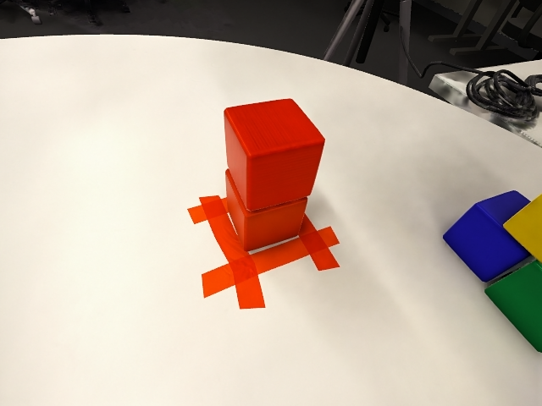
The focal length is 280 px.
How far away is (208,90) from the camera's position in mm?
380

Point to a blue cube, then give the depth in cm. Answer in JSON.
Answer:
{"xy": [470, 236], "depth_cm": 22.3}

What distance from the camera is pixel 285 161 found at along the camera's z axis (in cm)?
16.3

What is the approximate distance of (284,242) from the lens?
9.21 inches

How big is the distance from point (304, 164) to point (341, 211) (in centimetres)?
10.6

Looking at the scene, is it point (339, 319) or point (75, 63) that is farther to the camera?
point (75, 63)

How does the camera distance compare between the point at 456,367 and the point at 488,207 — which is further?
the point at 488,207

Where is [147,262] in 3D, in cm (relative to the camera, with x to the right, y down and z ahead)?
(-9.4, 4.6, 21.2)

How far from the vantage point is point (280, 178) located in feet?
0.567

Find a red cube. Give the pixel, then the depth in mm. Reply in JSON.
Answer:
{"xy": [286, 158], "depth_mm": 161}

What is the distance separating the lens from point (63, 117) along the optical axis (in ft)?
1.033

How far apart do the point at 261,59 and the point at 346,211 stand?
12.67 inches

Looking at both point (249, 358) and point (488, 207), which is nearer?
point (249, 358)

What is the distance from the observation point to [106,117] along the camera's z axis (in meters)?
0.322

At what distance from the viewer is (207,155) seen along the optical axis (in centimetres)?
29.5

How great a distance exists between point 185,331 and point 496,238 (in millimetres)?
231

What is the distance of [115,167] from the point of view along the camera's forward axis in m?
0.273

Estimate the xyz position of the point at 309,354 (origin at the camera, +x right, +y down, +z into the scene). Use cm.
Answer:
(2.5, 9.9, 18.1)

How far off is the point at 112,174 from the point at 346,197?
0.228m
